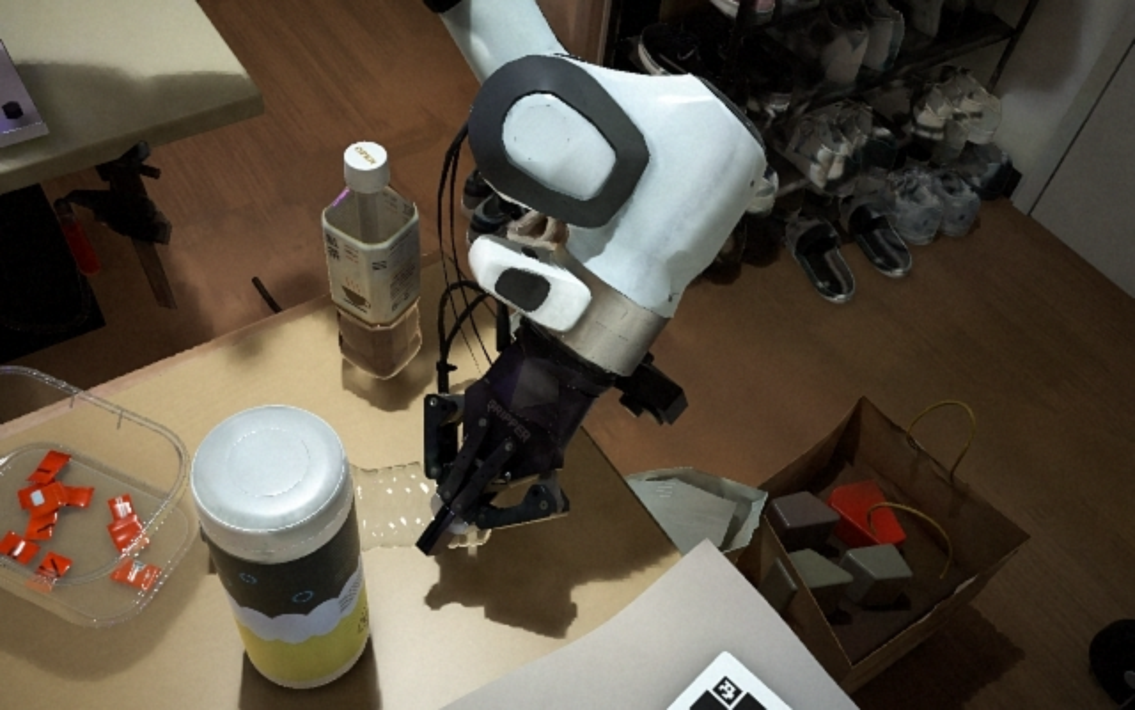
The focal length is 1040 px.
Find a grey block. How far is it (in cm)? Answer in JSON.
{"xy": [882, 570], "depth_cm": 133.4}
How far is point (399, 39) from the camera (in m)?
2.406
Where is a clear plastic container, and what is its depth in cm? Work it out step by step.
Position in the image: (117, 465)
Endpoints: (100, 397), (100, 627)
Size in the image = 627 - 397 = 230 px
Actual size ≈ 15.6 cm
Depth = focal length × actual size / size in the image = 1040 × 15.6 / 230 = 70.5 cm
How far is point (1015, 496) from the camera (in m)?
1.770
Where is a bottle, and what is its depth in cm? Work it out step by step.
Position in the image: (366, 288)
Endpoints: (329, 279), (419, 277)
Size in the image = √((419 - 329)² + (279 - 277)²) = 90 px
Actual size ≈ 6.8 cm
Depth = focal length × actual size / size in the image = 1040 × 6.8 / 90 = 78.6 cm
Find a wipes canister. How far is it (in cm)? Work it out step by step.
Position in the image: (298, 556)
Endpoints: (215, 564), (357, 528)
Size in the image = √((357 - 215)² + (564 - 528)²) = 146 px
Actual size ≈ 8.0 cm
Depth = focal length × actual size / size in the image = 1040 × 8.0 / 146 = 57.0 cm
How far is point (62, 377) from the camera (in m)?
1.744
